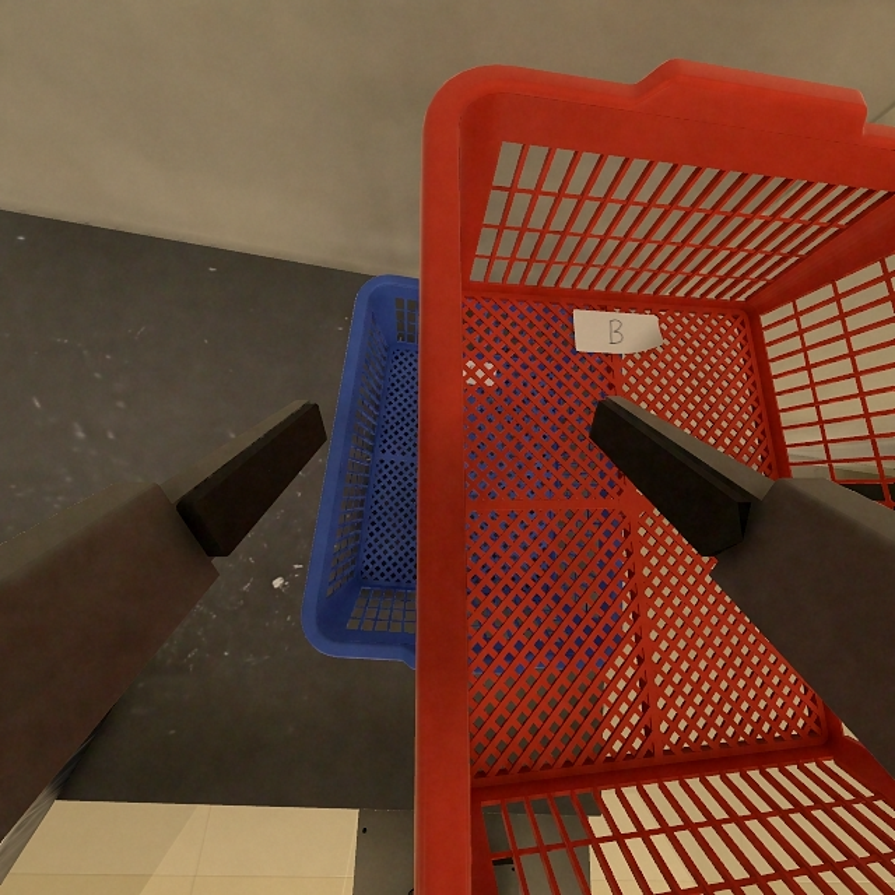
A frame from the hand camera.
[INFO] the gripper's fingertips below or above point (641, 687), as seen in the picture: above
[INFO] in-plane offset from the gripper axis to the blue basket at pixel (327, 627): 4.0 inches to the left, then 8.0 inches down
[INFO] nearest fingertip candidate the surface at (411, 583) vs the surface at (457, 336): the surface at (457, 336)
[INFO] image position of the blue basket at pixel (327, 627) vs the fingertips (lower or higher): lower
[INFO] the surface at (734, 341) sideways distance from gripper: 8.3 inches to the right
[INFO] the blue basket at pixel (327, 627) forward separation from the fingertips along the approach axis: 1.6 inches
